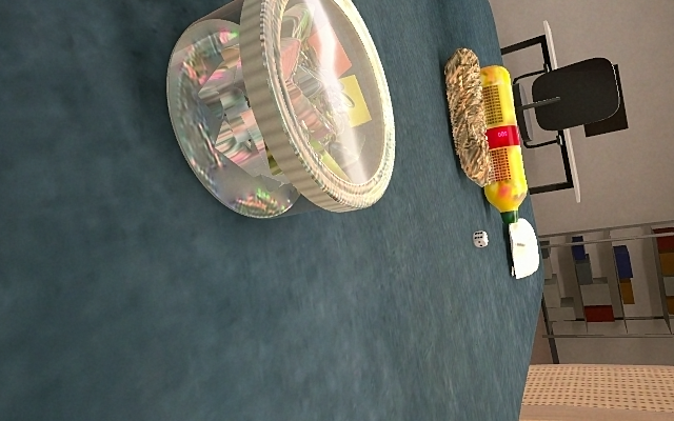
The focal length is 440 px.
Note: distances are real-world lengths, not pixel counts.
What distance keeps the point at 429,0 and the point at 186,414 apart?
54.9 centimetres

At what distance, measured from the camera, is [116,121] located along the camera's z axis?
6.15 inches

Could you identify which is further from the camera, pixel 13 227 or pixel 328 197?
pixel 328 197

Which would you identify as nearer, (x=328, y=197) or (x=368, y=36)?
(x=328, y=197)

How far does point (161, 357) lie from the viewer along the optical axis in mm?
157

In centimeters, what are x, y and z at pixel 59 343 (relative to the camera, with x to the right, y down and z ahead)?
(-8.2, 3.9, 12.9)

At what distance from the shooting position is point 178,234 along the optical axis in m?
0.172

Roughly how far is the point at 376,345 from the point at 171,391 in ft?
0.540

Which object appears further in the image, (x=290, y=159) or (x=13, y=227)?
(x=290, y=159)

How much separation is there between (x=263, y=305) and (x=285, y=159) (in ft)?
0.271

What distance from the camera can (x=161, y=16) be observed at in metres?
0.181

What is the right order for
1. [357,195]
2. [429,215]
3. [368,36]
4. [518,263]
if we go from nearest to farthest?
[357,195]
[368,36]
[429,215]
[518,263]

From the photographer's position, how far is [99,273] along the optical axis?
14.3 centimetres

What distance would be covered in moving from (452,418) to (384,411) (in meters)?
0.139

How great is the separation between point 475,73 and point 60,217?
1.657 ft

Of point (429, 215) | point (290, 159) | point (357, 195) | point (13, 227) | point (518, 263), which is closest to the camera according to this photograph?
point (13, 227)

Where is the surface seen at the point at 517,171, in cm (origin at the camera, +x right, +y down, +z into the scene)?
(25.6, -5.6, 62.1)

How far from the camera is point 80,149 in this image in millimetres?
144

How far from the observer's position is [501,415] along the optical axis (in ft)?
1.793

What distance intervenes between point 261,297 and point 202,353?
0.135ft

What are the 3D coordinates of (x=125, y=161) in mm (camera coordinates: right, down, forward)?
(-76, -18, 157)

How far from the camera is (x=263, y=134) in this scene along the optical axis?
154mm

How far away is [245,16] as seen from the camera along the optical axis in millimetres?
153
